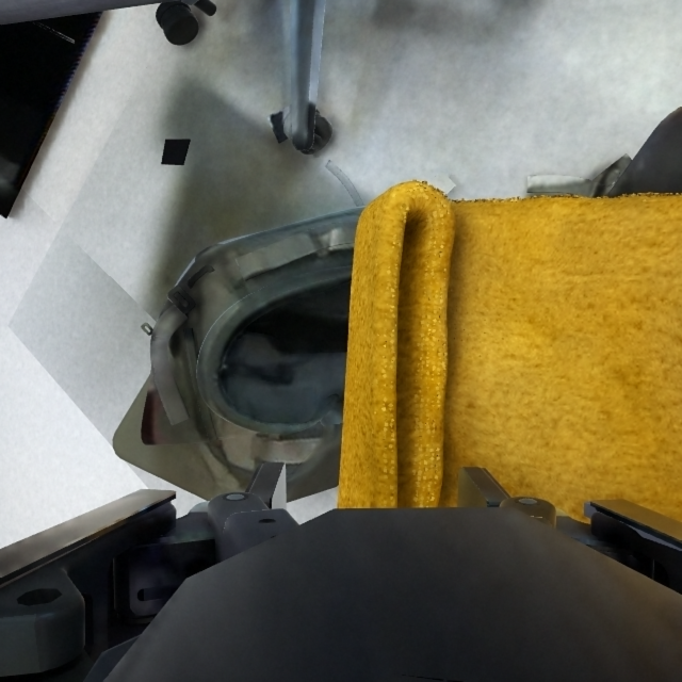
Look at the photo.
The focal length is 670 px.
Question: I'm wondering how far the green rucksack seen at [276, 290] is from the point at [471, 352]. Give it in centimeters.
Answer: 40.9

Question: Let me check the distance from the point at [416, 257] to the point at [306, 111]. Give it in centimeters.
Answer: 80.2

Question: Identify the one closer to the camera: the green rucksack seen at [276, 290] or the point at [501, 286].
Answer: point at [501, 286]

Question: the point at [306, 111] further from lens than the point at [373, 565]
Answer yes or no.
Answer: Yes

Question: Tell me the distance from the viewpoint to the point at [471, 352]. Give it in centimeters.
Answer: 22.8

